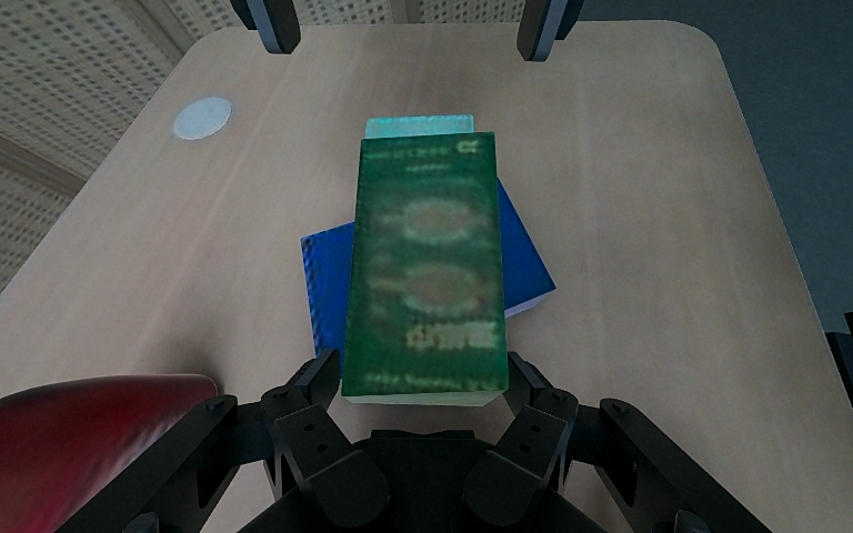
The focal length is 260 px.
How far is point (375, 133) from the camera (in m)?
0.21
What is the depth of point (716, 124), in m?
0.26
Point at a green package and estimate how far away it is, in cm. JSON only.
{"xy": [408, 317], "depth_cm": 12.9}
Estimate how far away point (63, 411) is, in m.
0.12
